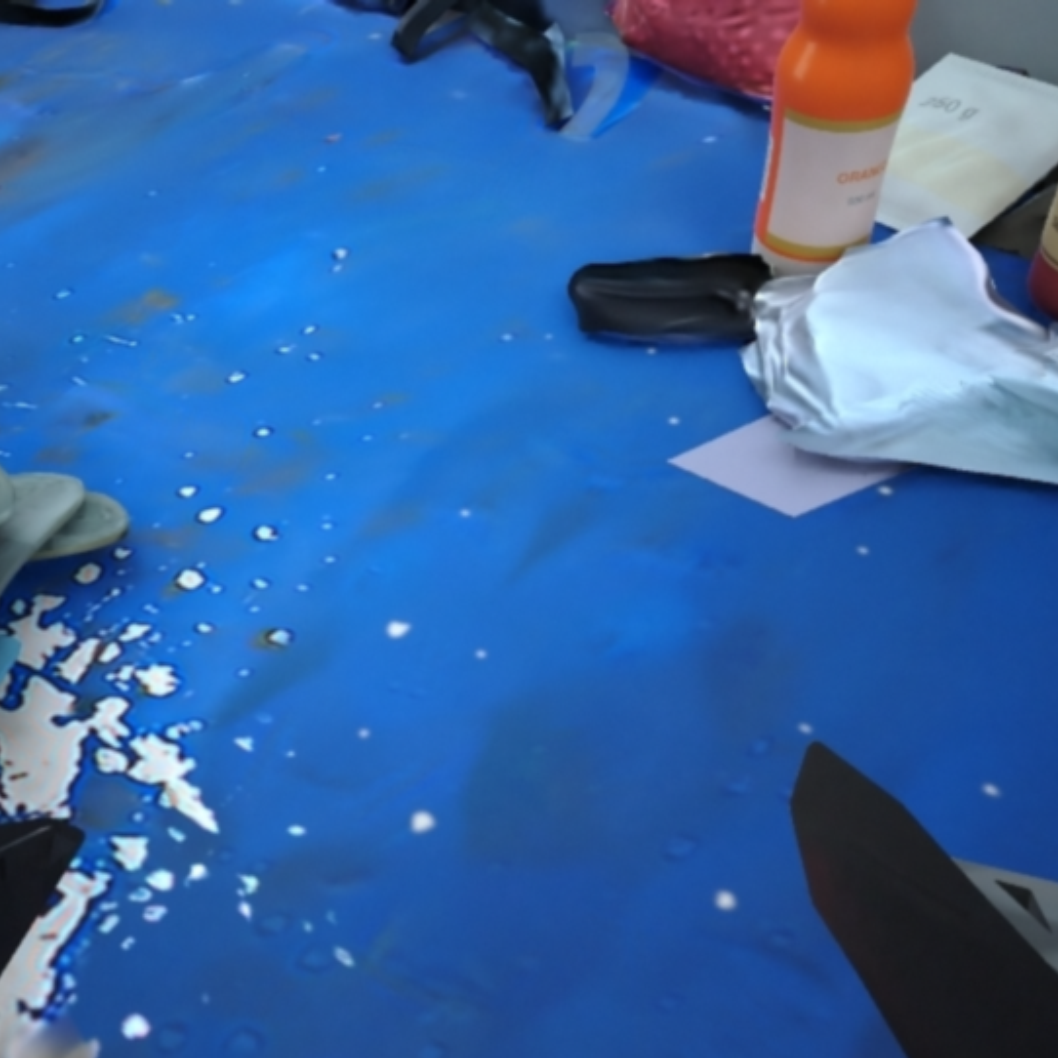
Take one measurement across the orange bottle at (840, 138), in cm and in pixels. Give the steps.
Real size ≈ 6.3 cm
Opposite edges: (769, 129), (891, 145)
Size in pixels = √((891 - 769)² + (145 - 129)²) = 123 px
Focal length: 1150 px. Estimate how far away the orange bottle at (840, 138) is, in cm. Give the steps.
Depth = focal length · real size / size in pixels = 1150 · 6.3 / 123 = 58.9 cm
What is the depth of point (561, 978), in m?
0.400
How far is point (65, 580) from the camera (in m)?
0.541
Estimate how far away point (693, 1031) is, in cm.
38.6
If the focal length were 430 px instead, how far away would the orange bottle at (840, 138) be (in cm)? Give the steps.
Depth = focal length · real size / size in pixels = 430 · 6.3 / 123 = 22.0 cm
